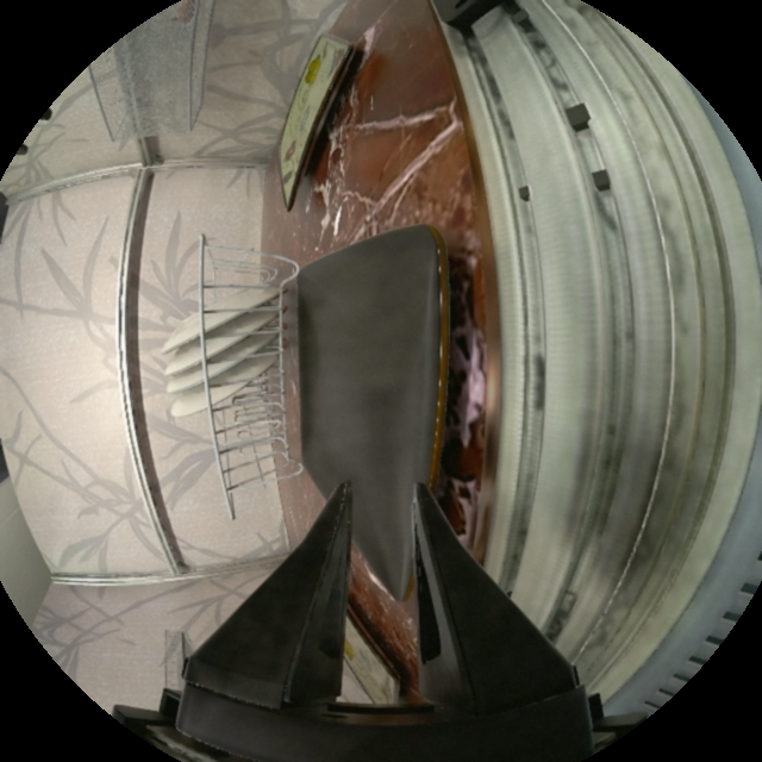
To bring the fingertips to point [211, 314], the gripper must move 7.6 inches to the left, 0.1 inches up and 8.6 inches forward.
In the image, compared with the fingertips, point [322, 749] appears lower.
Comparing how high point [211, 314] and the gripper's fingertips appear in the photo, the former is higher.
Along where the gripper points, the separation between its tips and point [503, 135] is 2.4 inches.
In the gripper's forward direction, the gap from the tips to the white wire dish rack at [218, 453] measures 5.2 inches.
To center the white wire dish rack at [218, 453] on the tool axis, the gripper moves 7.0 inches to the left and 4.8 inches down.
